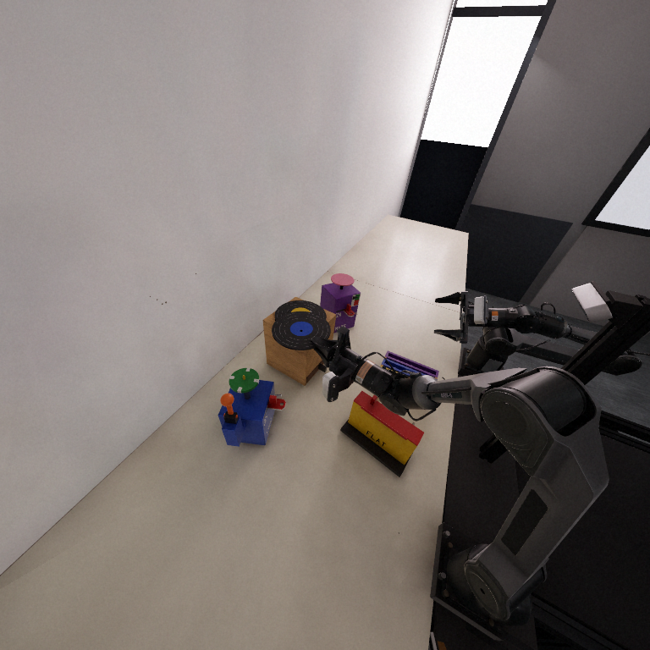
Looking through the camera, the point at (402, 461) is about 61.2 centimetres away.
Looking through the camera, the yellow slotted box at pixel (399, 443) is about 58.6 centimetres away.
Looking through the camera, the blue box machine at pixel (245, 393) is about 58.2 centimetres away.
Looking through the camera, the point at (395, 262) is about 152.9 centimetres away.
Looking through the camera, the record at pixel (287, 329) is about 64.2 centimetres away.
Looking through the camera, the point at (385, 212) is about 218.5 centimetres away.
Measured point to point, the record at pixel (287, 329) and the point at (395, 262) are 109.9 centimetres apart.
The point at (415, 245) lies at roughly 178.2 centimetres from the camera.
